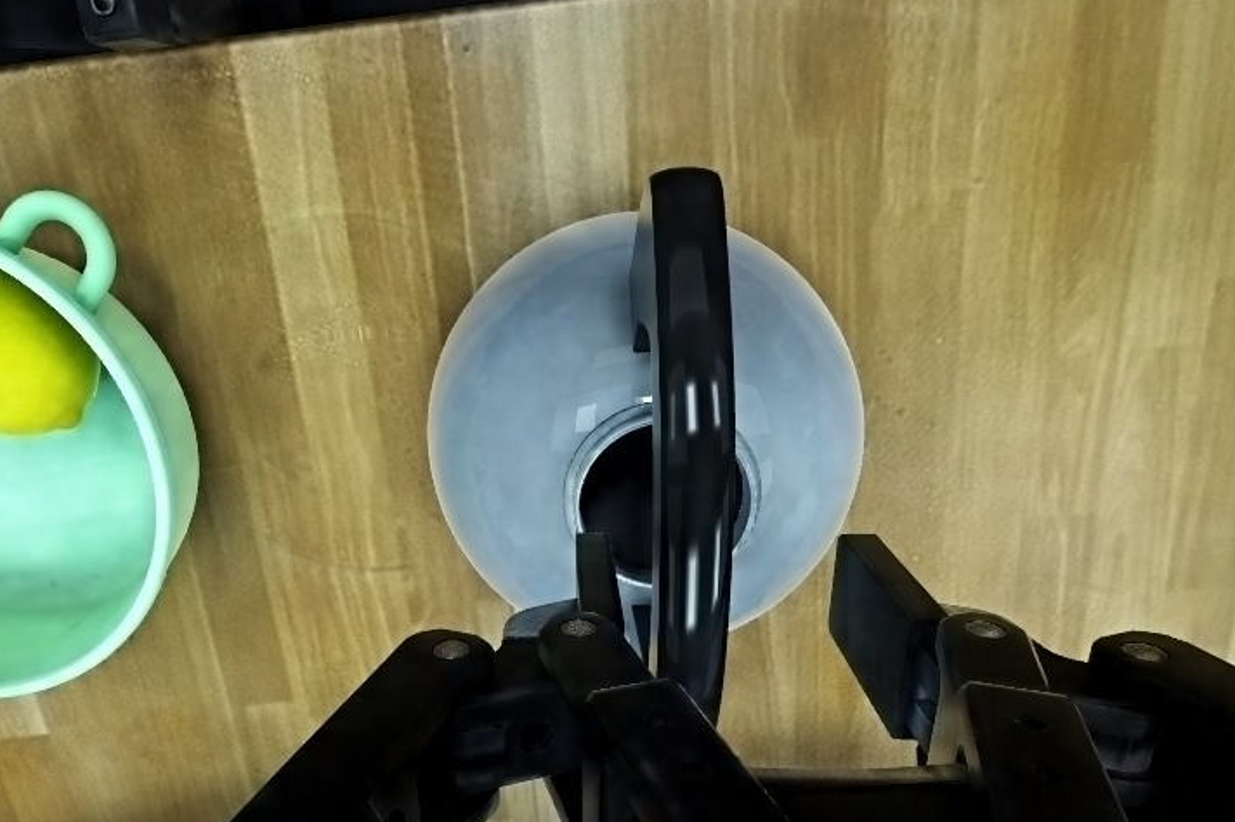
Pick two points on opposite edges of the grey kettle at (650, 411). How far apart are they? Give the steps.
Real span: about 12.4 cm
Endpoints: (471, 299), (839, 531)
Span in pixels = sqrt((839 - 471)^2 + (531 - 299)^2) = 435 px
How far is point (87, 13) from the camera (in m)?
0.224
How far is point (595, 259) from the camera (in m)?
0.227
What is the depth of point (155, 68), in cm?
26.8
